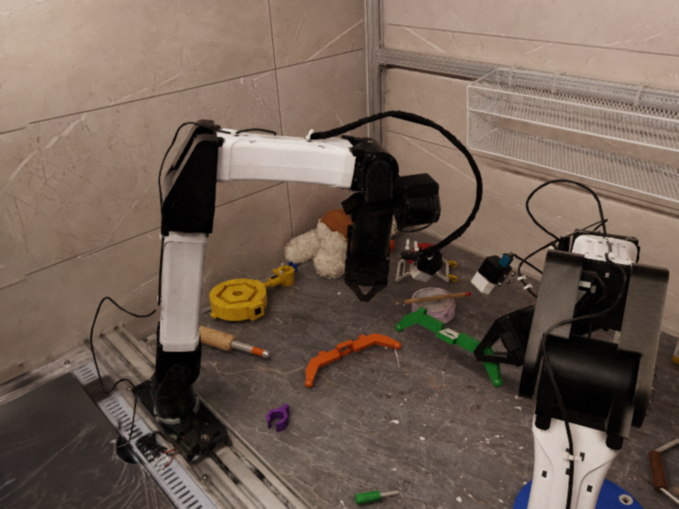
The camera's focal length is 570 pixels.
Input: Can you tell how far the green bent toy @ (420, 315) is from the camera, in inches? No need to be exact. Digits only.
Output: 35
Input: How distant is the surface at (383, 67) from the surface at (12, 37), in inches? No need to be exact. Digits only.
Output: 31
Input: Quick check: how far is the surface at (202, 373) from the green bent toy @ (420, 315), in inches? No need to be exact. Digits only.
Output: 16
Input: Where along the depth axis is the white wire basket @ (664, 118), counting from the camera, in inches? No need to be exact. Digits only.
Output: 33
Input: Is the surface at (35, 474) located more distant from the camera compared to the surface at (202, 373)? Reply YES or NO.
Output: NO
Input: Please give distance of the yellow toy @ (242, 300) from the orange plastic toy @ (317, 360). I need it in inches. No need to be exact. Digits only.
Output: 9
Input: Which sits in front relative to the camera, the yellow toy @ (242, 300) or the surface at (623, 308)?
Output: surface at (623, 308)
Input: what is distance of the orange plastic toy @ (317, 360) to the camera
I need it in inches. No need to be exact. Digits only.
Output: 40
